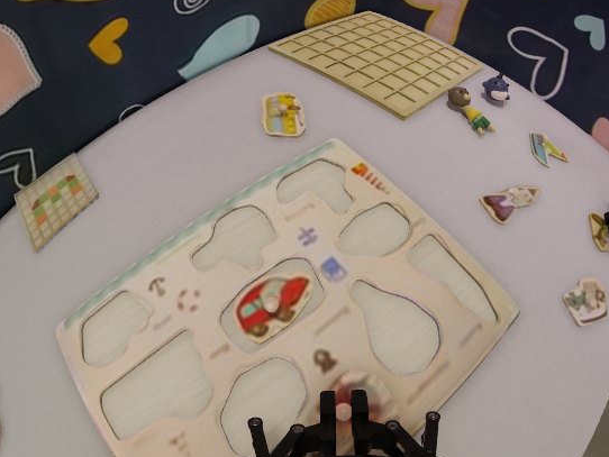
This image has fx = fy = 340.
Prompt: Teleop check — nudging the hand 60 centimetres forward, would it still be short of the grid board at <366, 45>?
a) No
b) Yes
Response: a

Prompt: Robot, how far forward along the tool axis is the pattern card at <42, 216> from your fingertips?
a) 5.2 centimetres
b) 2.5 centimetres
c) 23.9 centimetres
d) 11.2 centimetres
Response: d

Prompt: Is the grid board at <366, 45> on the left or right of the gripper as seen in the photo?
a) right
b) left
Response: a

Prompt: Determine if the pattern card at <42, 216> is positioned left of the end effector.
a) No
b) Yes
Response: b

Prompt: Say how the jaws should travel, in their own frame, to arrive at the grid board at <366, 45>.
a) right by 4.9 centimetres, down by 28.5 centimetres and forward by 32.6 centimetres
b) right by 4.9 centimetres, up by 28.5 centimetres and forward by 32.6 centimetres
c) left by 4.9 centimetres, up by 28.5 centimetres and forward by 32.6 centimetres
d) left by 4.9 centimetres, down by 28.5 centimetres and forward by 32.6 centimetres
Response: b

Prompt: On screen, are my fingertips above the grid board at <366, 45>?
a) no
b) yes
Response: a

